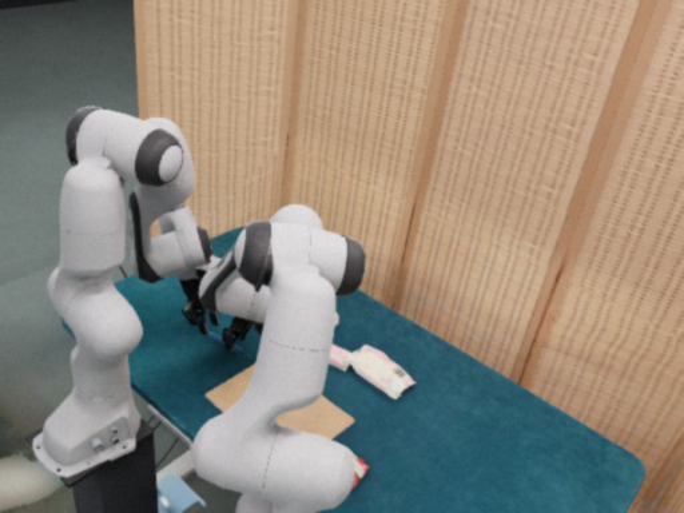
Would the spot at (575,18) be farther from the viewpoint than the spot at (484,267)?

No

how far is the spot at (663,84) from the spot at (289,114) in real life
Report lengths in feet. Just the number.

3.8

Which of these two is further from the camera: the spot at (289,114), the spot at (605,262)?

spot at (289,114)

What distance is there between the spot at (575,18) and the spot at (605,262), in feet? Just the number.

2.1

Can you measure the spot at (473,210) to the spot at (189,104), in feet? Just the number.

3.2

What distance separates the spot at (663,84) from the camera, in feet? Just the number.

5.0

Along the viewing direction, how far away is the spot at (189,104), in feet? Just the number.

7.2

